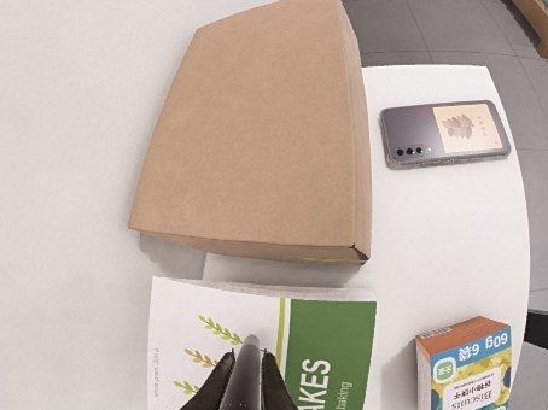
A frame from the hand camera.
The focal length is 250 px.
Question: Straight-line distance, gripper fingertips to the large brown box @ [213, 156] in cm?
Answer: The gap between the jaw tips and the large brown box @ [213, 156] is about 13.6 cm.

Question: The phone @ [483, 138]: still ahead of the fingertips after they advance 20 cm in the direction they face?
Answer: Nope.

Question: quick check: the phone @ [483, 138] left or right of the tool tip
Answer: In the photo, the phone @ [483, 138] is found to the right of the gripper.

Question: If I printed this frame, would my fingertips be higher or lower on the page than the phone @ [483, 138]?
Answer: In the frame, the fingertips appear lower than the phone @ [483, 138].

